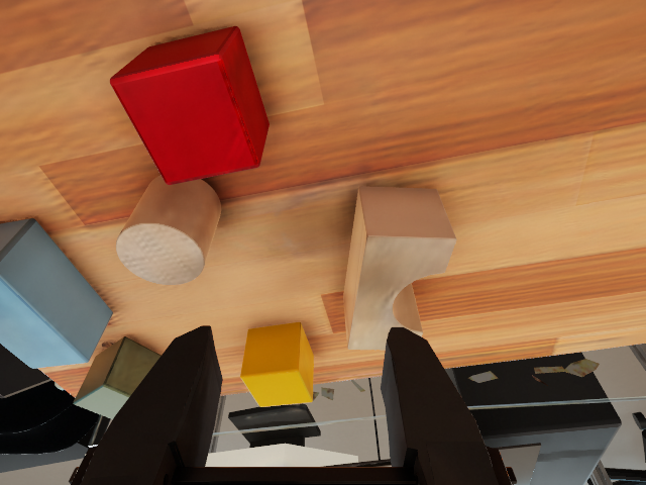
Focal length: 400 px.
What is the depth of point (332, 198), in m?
0.15
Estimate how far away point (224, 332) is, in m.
0.21
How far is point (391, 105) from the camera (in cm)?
12.9
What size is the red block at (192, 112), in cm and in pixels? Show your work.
Actual span ≈ 3.8 cm
Opposite edges: (170, 41), (212, 176)
Span in pixels = √((212 − 170)² + (176 − 41)²) = 141 px
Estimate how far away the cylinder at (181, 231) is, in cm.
12.7
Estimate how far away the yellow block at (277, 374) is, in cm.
20.3
